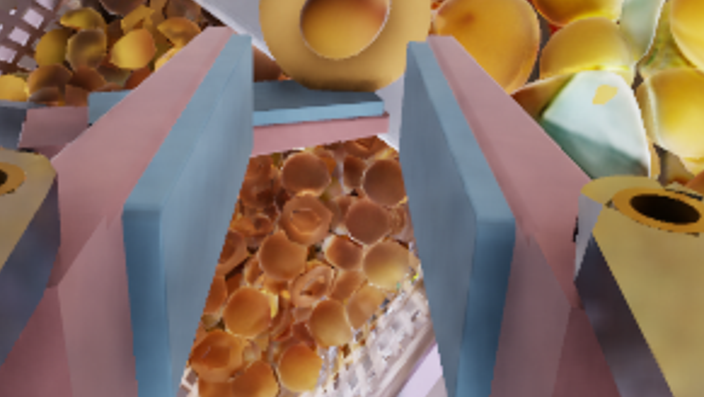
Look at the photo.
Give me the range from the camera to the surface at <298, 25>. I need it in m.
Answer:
0.141
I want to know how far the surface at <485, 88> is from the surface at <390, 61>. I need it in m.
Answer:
0.066
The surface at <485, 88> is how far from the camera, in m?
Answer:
0.081
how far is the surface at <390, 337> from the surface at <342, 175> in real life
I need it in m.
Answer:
0.127
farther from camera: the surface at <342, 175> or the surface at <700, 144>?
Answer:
surface at <342, 175>
